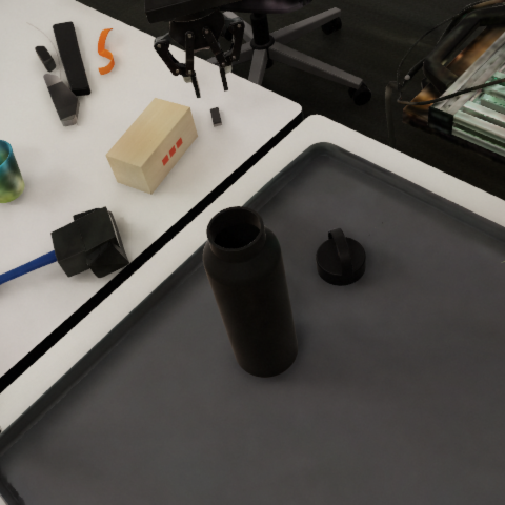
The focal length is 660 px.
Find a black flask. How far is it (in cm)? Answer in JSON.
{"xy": [242, 250], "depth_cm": 57.7}
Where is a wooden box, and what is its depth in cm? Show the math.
Pixel: (176, 127)
Edges: (121, 183), (184, 105)
Apparent span = √((184 − 121)² + (183 − 105)²) = 100 px
Actual span ≈ 15.1 cm
Depth = focal length × actual span / apparent span = 660 × 15.1 / 100 = 99.7 cm
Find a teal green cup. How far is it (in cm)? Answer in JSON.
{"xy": [1, 180], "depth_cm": 98.8}
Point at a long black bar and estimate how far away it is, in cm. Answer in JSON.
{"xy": [69, 65], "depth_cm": 119.7}
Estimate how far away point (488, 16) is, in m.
1.064
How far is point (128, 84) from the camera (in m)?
1.150
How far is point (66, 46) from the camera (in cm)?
123.8
